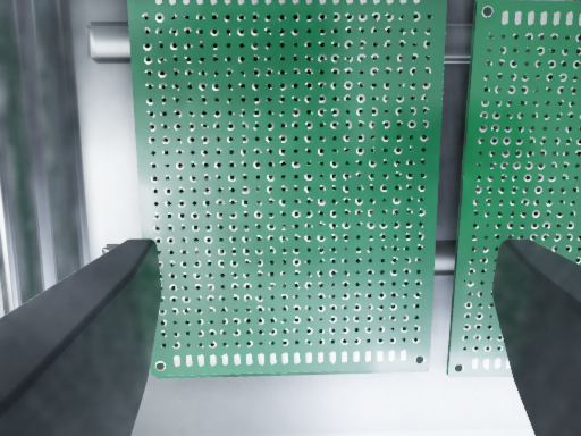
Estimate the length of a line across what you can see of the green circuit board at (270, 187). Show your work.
True size ≈ 6.0 cm
Edges: (138, 187), (437, 187)
Size in the image = 437 − 138 = 299 px
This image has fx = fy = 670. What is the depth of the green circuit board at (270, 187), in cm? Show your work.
Distance from the camera = focal length × true size ÷ size in the image = 670 × 6.0 ÷ 299 = 13.4 cm
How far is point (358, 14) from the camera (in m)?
0.126
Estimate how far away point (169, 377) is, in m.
0.145
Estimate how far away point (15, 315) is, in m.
0.074
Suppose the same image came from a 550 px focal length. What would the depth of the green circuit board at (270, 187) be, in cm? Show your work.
Distance from the camera = focal length × true size ÷ size in the image = 550 × 6.0 ÷ 299 = 11.0 cm
